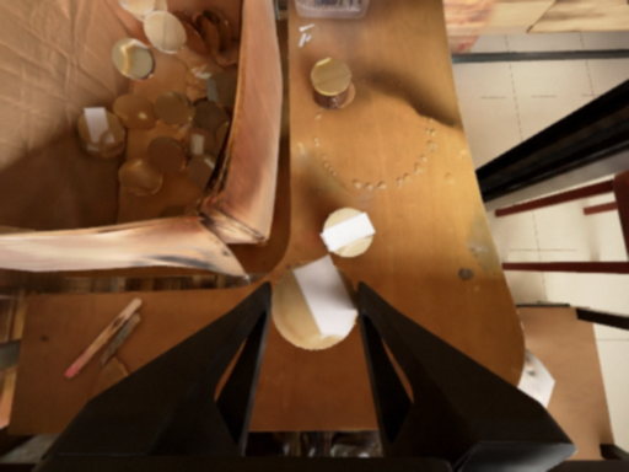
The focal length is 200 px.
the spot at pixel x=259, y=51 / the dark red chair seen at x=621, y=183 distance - 102.2 cm.
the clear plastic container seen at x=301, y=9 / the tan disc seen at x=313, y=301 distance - 39.3 cm.
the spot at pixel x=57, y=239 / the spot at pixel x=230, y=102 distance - 26.7 cm.
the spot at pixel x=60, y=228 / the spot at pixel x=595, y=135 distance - 78.1 cm.
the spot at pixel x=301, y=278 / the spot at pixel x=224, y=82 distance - 33.5 cm.
